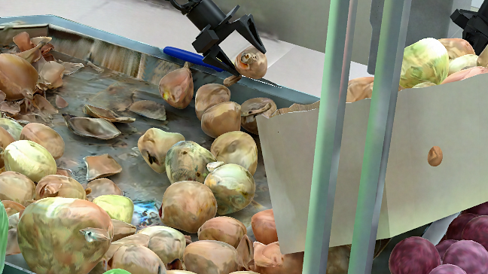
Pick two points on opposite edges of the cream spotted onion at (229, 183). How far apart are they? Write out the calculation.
Actual size ≈ 9.3 cm
Edge pixels: (220, 161), (241, 209)
Size in the image = √((241 - 220)² + (209 - 161)²) = 52 px
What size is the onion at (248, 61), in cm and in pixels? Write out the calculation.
Actual size ≈ 6.4 cm
Edge pixels: (238, 54), (265, 73)
Size in the image = √((265 - 238)² + (73 - 54)²) = 33 px
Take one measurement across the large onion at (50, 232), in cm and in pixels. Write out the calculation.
Actual size ≈ 14.0 cm
Edge pixels: (18, 220), (105, 253)
Size in the image = √((105 - 18)² + (253 - 220)²) = 93 px
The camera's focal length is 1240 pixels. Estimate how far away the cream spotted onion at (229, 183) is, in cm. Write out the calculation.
Distance from the camera = focal length · actual size / size in the image = 1240 · 9.3 / 52 = 221.8 cm
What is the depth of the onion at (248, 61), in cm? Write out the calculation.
Distance from the camera = focal length · actual size / size in the image = 1240 · 6.4 / 33 = 240.5 cm
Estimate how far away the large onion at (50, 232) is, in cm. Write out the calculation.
Distance from the camera = focal length · actual size / size in the image = 1240 · 14.0 / 93 = 186.7 cm
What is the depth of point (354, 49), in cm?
432.4
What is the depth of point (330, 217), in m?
1.644
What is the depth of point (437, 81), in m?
1.996
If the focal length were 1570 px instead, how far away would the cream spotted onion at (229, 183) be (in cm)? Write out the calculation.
Distance from the camera = focal length · actual size / size in the image = 1570 · 9.3 / 52 = 280.8 cm
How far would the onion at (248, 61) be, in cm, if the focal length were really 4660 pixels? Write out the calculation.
Distance from the camera = focal length · actual size / size in the image = 4660 · 6.4 / 33 = 903.8 cm
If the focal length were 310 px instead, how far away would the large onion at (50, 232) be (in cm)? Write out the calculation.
Distance from the camera = focal length · actual size / size in the image = 310 · 14.0 / 93 = 46.7 cm
